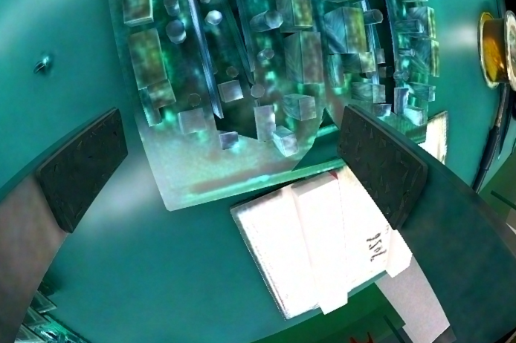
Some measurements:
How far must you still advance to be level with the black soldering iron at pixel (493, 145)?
0.067 metres
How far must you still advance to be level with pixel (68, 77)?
0.021 metres
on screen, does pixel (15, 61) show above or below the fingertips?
above
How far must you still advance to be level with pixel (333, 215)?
0.014 metres
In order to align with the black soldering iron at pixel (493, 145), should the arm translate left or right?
right
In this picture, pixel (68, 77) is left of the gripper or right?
left
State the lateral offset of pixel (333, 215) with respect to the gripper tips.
right 0.064 metres
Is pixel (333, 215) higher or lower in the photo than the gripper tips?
lower
